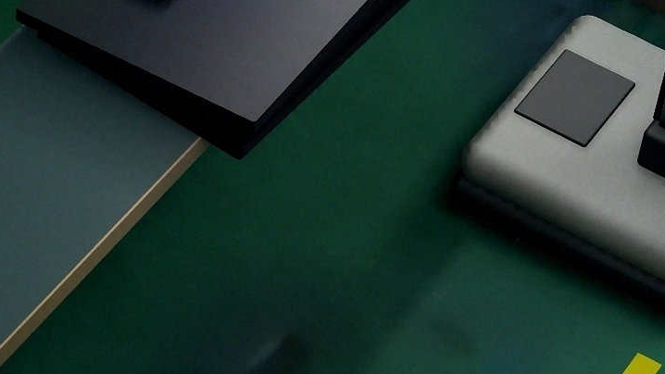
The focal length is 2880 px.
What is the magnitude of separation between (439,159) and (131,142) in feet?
3.859

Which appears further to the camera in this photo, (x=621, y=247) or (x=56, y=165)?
(x=621, y=247)

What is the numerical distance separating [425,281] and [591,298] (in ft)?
0.985

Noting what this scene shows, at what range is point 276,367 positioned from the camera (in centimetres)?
500.8

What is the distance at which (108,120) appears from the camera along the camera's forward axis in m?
4.348

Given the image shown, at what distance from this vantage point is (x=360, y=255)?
5.204 meters

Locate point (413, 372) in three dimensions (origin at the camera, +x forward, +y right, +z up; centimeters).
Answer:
(503.1, 14.1, -32.4)

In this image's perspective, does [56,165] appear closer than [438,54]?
Yes

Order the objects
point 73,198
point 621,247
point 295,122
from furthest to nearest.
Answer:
point 295,122 → point 621,247 → point 73,198

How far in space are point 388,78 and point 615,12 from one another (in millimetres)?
509

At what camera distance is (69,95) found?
14.357 feet

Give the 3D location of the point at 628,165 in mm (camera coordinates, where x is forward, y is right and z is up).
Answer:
(5159, 529, 39)

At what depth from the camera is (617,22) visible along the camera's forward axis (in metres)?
5.689

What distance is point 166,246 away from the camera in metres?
5.175

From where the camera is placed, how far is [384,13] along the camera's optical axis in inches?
178.31

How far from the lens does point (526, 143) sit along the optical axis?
16.964 ft

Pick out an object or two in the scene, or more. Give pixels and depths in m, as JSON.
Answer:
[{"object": "long black slab", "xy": [379, 18], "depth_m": 4.521}]

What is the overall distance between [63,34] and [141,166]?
0.235m
